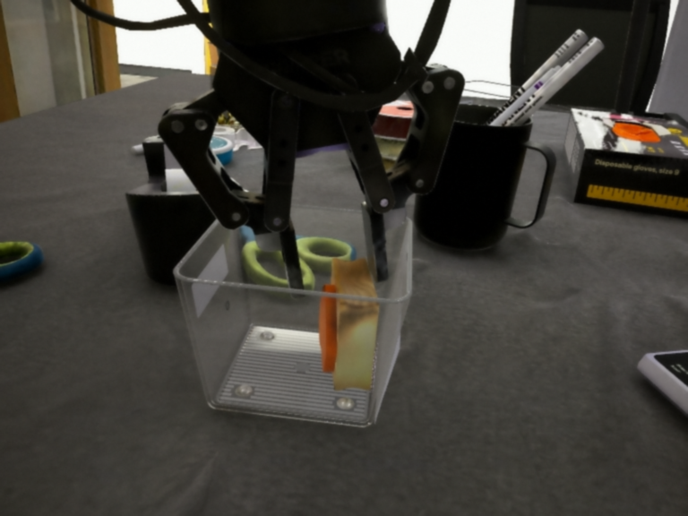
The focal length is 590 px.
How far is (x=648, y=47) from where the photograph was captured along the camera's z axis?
173.5 centimetres

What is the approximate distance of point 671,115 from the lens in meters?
1.725

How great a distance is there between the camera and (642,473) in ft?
0.848

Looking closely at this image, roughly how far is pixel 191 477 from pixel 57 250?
0.260m

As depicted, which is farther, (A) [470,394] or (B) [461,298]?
(B) [461,298]

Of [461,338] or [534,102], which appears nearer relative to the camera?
[461,338]

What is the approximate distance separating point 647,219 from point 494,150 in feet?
0.810

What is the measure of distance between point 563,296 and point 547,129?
602 mm

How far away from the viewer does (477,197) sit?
1.465 ft

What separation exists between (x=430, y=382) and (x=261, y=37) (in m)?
0.194

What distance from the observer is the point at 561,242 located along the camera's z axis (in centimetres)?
51.1

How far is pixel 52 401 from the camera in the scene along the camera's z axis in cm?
28.2

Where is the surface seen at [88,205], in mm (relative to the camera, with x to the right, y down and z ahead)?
(-225, -46, 518)

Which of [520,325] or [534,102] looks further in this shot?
[534,102]

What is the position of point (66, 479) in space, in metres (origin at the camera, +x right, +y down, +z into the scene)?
(-0.113, 0.090, 0.239)

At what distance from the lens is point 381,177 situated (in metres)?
0.277

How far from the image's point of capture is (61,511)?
0.739 feet
